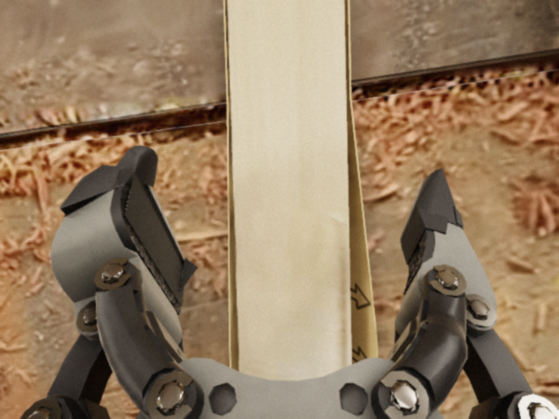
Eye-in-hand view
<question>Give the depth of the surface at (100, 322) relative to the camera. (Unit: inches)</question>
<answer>2.7 inches</answer>
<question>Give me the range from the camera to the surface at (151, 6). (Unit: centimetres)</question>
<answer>16.6 centimetres</answer>
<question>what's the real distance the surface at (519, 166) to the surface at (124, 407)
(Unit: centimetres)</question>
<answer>25.5 centimetres</answer>
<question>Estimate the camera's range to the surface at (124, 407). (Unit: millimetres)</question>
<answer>188 millimetres</answer>
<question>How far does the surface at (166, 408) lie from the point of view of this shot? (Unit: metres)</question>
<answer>0.058 metres</answer>
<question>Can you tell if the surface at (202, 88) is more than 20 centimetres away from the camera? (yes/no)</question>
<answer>No</answer>
